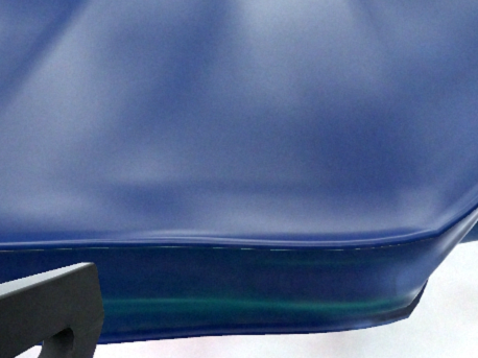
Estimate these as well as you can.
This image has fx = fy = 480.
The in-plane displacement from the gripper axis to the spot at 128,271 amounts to 7.0 centimetres left and 5.1 centimetres down.
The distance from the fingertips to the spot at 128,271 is 12.5 centimetres.
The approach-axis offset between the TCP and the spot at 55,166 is 10.2 centimetres.
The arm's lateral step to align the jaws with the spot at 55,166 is 9.8 centimetres left.
